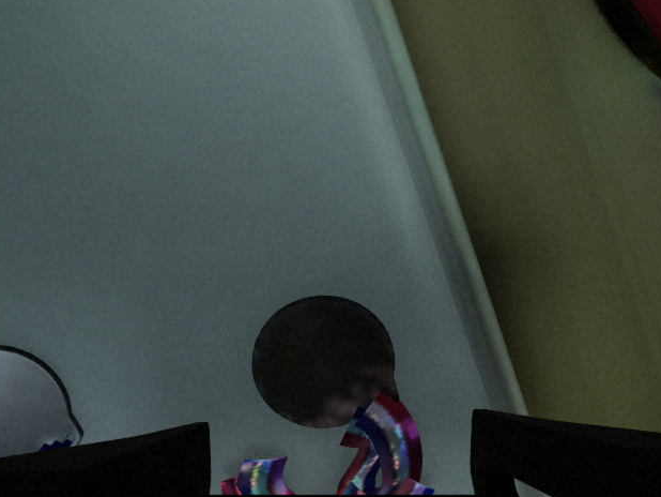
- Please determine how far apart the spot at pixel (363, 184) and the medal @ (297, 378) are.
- 0.06 m
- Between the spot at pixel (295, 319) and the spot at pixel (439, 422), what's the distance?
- 0.05 m
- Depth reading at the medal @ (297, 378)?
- 0.21 m
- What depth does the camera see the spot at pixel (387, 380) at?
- 0.21 m
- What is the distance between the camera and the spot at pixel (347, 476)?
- 0.21 m
